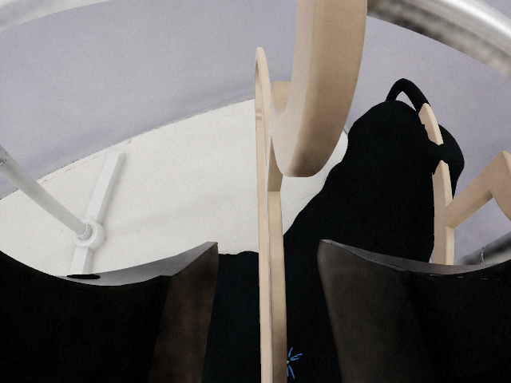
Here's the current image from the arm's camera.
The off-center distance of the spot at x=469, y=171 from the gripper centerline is 335 mm to the right.
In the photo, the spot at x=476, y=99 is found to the right of the gripper.
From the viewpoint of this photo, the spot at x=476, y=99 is 264 mm away.
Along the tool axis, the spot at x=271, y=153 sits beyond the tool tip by 17 mm.
